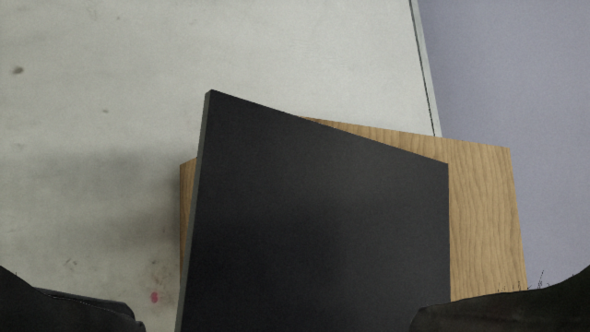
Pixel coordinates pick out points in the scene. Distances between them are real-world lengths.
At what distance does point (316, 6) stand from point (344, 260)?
23.6cm

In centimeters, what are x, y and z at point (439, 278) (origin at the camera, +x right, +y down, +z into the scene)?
(6.2, 4.8, 18.9)

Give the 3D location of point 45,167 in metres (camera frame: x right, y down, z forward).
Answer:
(-0.121, 0.001, 0.216)

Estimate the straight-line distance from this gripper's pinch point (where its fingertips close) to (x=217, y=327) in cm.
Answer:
3.3

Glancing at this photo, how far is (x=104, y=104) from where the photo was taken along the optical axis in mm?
237

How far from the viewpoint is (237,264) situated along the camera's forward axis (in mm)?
137

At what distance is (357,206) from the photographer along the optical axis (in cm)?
16.9

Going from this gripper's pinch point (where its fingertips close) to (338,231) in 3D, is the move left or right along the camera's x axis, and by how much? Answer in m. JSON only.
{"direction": "right", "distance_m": 0.020}

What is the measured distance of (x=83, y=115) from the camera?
23.0 cm

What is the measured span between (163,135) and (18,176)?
74 millimetres

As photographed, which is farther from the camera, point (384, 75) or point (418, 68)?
point (418, 68)

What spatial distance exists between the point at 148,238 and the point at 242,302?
0.120 m

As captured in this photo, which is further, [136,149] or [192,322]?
[136,149]

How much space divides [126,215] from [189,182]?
3.6 centimetres

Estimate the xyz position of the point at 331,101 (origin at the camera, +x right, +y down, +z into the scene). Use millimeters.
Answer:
(27, -48, 330)

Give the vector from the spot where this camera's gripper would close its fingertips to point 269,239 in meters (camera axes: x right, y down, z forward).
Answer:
(-0.004, -0.009, 0.038)

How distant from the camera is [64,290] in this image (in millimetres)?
212

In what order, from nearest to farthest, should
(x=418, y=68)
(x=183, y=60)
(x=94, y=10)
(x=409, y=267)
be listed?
(x=409, y=267), (x=94, y=10), (x=183, y=60), (x=418, y=68)

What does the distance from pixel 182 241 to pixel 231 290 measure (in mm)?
116

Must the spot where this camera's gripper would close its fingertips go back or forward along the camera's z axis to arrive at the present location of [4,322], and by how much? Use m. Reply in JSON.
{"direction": "back", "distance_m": 0.047}

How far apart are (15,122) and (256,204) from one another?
14.2 cm

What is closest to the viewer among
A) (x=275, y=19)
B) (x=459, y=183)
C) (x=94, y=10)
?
(x=459, y=183)

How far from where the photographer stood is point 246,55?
0.964ft

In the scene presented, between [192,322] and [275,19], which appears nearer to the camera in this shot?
[192,322]

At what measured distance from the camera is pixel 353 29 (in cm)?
35.7

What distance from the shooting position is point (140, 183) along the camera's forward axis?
0.789 feet

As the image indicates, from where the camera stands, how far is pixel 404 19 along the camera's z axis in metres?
0.398
